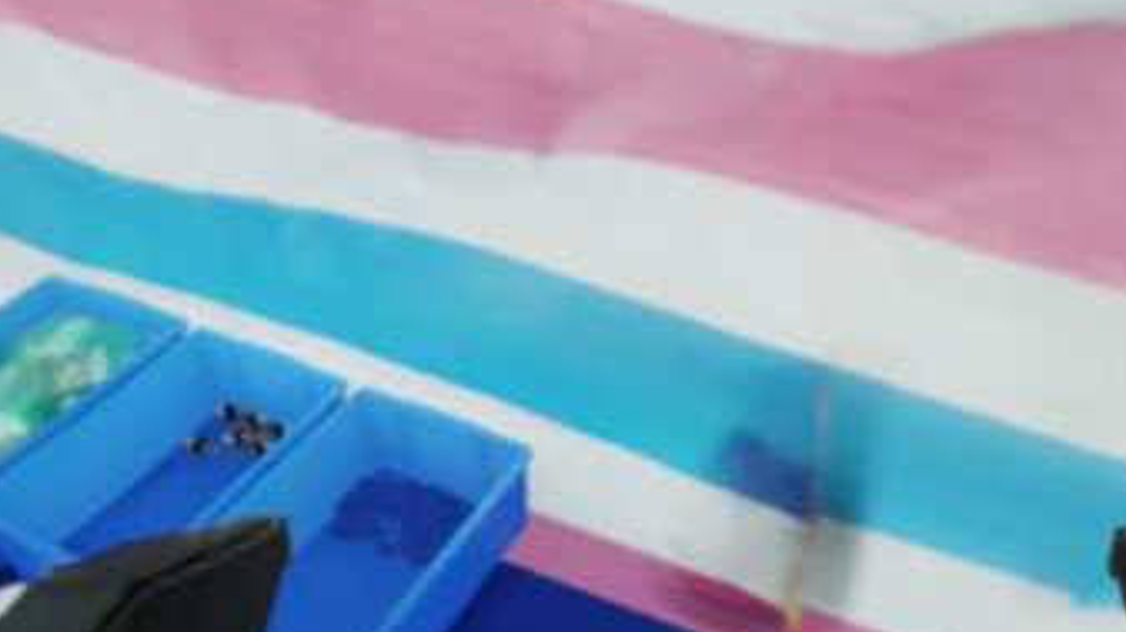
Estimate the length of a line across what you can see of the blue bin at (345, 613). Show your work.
Real size ≈ 10.0 cm
Opposite edges: (264, 475), (455, 618)
Apparent size = √((455 - 264)² + (618 - 475)²) = 239 px
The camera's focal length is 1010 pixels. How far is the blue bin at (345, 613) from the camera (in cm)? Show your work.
Distance = focal length · real size / apparent size = 1010 · 10.0 / 239 = 42.3 cm
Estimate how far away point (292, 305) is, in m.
0.492
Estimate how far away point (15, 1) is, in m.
0.456
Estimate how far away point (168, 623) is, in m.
0.077
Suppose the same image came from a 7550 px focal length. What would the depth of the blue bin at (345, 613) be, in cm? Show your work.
Distance = focal length · real size / apparent size = 7550 · 10.0 / 239 = 315.9 cm
